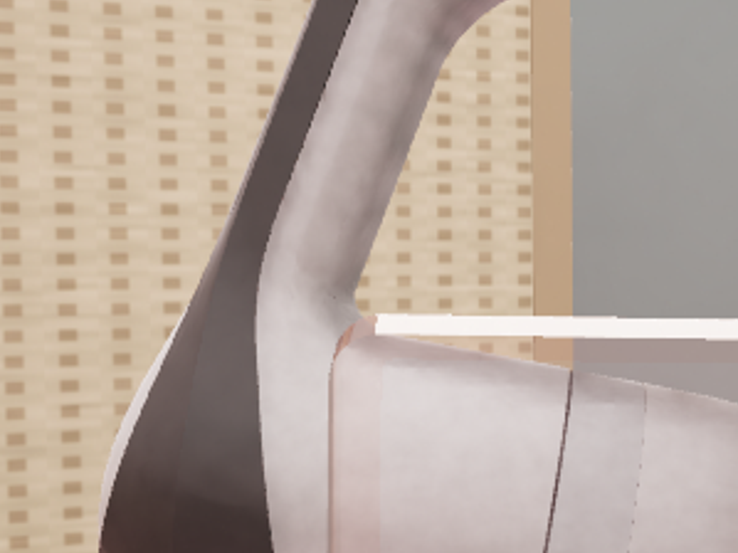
- proximity winner pixel x=529, y=238 vs pixel x=188, y=332: Pixel x=188, y=332.
- pixel x=6, y=329 distance from lens: 3.9 feet.
- pixel x=171, y=164 camera range: 4.0 feet.
- lens-to-pixel x=245, y=48 distance: 4.1 feet.
- range to pixel x=33, y=238: 3.9 feet.
- distance camera to pixel x=450, y=307: 4.3 feet.
